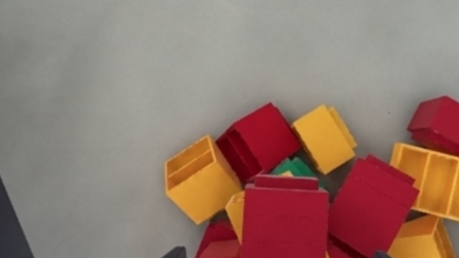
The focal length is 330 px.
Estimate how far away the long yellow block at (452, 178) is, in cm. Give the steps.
True span ≈ 3.2 cm
Edge pixels: (444, 216), (458, 157)
Apparent span = √((458 − 444)² + (216 − 157)²) = 61 px
Distance from the camera = focal length × true span ÷ apparent span = 330 × 3.2 ÷ 61 = 17.3 cm
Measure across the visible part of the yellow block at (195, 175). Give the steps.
True span ≈ 4.4 cm
Edge pixels: (180, 152), (220, 212)
Apparent span = √((220 − 180)² + (212 − 152)²) = 72 px
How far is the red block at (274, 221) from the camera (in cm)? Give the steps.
True span ≈ 3.1 cm
Edge pixels: (243, 220), (327, 224)
Apparent span = √((327 − 243)² + (224 − 220)²) = 84 px
Distance from the camera = focal length × true span ÷ apparent span = 330 × 3.1 ÷ 84 = 12.2 cm
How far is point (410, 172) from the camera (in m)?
0.18
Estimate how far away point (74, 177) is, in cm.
20.5
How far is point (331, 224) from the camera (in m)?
0.16
